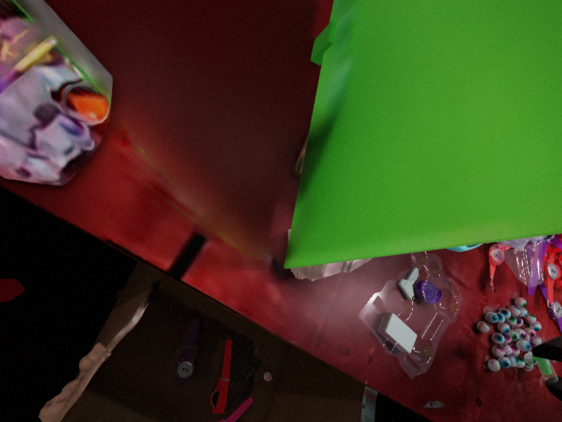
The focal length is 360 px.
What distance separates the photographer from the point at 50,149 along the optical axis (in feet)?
1.219

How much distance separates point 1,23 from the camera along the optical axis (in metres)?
0.374

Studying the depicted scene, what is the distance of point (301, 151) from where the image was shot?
1.714ft

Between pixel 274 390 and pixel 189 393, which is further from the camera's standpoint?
pixel 274 390

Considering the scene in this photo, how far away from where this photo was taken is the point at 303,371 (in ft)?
2.526

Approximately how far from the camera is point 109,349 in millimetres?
441

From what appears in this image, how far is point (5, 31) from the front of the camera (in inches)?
14.71

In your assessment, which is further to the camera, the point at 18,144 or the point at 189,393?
the point at 189,393

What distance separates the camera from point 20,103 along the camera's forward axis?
364mm

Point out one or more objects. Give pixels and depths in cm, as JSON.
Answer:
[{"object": "white rectangular block", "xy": [388, 324], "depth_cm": 51.1}, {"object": "red strap", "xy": [219, 395], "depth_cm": 74.7}, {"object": "clear plastic blister tray", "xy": [420, 307], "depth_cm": 54.5}, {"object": "red toy watch", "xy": [549, 269], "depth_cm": 70.6}]

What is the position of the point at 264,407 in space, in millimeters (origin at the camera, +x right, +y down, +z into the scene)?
(-37, 441, 816)

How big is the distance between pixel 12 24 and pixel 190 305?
22.63 inches

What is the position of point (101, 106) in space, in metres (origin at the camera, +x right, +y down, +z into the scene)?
(-0.195, -0.113, 0.395)

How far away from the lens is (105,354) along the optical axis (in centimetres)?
43.8

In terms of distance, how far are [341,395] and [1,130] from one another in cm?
62.1

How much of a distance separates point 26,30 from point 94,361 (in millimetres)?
375

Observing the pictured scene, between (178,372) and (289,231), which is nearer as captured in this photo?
(289,231)

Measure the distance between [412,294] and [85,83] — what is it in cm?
52.0
